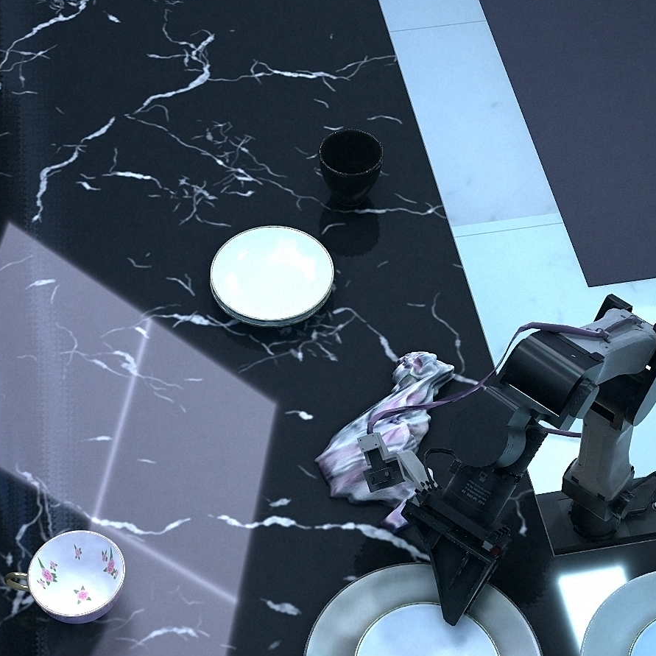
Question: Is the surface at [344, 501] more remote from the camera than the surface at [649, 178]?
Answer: No.

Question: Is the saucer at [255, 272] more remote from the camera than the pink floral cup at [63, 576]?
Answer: Yes.

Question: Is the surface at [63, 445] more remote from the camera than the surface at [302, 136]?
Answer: No.

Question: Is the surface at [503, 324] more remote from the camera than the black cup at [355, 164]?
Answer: Yes.

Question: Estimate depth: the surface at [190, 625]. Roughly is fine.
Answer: 1.4 m.

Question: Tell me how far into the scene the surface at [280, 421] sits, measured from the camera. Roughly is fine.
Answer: 1.6 m.

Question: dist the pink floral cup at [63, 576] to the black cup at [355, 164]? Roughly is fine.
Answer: 0.6 m.

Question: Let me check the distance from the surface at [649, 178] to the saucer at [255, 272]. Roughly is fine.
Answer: 1.5 m.

